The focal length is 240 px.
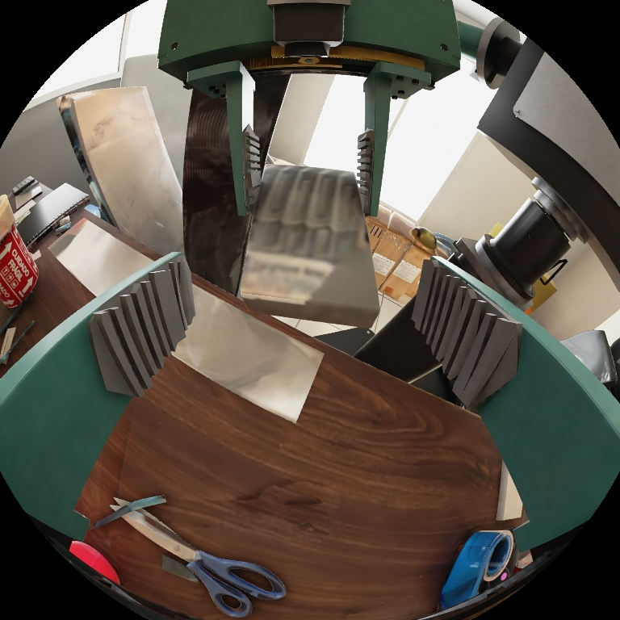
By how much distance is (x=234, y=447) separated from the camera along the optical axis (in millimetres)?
216

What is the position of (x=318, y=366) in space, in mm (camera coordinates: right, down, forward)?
(11, 71, 299)

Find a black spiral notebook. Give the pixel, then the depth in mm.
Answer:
[65,198], 294 mm

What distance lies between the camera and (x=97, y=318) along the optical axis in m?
0.034

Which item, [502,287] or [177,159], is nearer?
[502,287]

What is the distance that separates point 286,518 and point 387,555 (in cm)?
14.6

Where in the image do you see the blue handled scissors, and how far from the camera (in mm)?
(167, 542), 125 mm

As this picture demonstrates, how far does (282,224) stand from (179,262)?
5.8 centimetres

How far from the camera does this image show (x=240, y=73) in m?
0.070

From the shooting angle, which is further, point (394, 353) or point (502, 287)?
point (394, 353)

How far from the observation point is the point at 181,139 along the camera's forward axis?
2.177 feet

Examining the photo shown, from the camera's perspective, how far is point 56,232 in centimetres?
26.2

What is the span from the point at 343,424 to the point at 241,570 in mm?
215

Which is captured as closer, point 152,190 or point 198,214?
point 198,214

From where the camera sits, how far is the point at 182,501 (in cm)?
16.4

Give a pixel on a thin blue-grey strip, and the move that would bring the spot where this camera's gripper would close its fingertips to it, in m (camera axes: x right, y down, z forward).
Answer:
(150, 501), offset (-0.155, 0.196, 0.068)

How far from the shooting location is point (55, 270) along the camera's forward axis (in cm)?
23.5

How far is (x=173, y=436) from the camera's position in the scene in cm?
20.0

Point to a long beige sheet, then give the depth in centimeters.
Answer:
(281, 387), 26.9 centimeters

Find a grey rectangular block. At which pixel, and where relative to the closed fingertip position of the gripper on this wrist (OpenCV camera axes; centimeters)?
(322, 239), offset (0.7, -2.4, 2.9)

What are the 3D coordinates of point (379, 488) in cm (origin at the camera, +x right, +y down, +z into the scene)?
(8.5, 21.6, 22.8)

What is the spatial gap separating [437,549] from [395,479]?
15.0 cm
